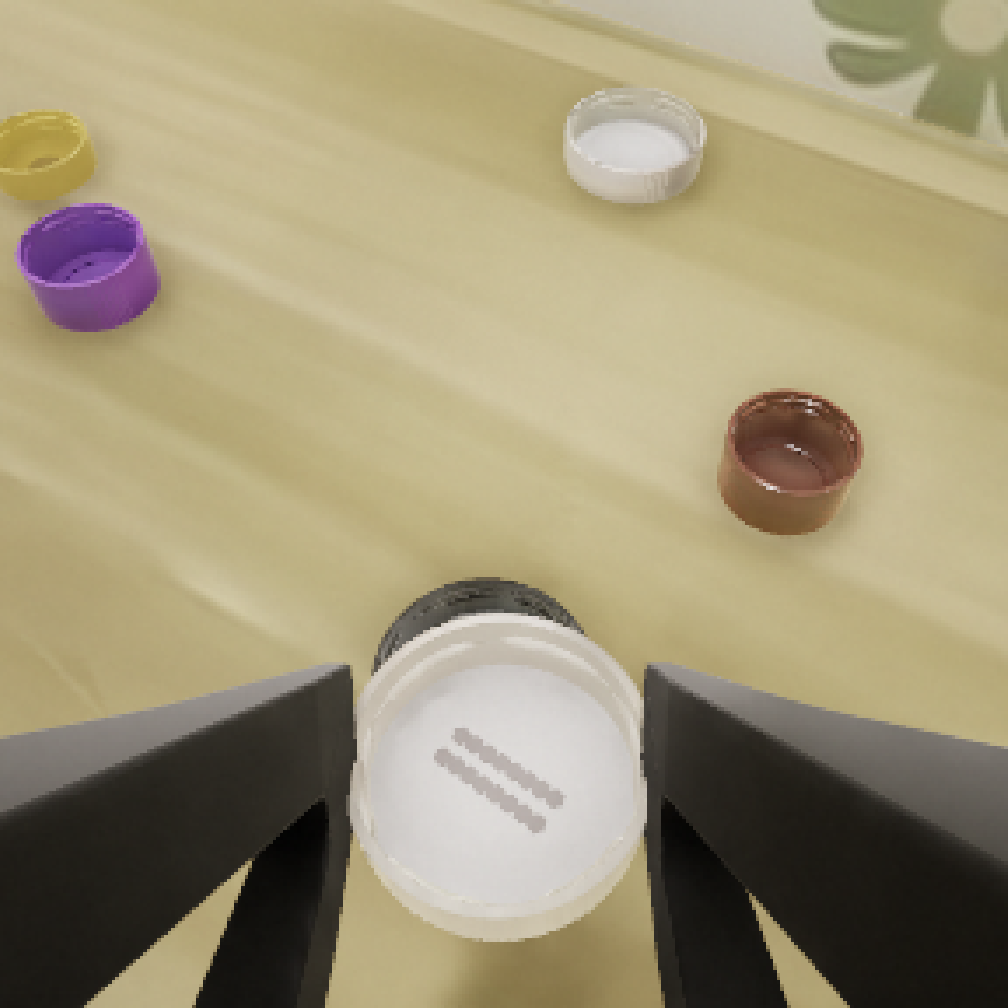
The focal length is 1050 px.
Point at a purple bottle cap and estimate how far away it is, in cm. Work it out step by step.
Pixel: (89, 271)
Opposite edges: (35, 294), (146, 239)
Size in pixels = sqrt((146 - 35)^2 + (294 - 239)^2) = 124 px
Physical size: about 3.0 cm
Depth = focal length * physical size / size in pixels = 1050 * 3.0 / 124 = 25.4 cm
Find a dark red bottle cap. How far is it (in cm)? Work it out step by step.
Pixel: (782, 474)
Opposite edges: (765, 531), (811, 392)
Size in pixels = sqrt((811 - 765)^2 + (531 - 392)^2) = 146 px
Physical size: about 3.3 cm
Depth = focal length * physical size / size in pixels = 1050 * 3.3 / 146 = 23.7 cm
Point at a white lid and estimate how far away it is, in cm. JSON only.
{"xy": [617, 155], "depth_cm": 30.8}
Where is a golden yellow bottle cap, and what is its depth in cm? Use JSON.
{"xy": [43, 159], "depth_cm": 30.8}
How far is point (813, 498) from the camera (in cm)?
22.2
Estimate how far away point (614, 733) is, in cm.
11.2
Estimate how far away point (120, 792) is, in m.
0.05
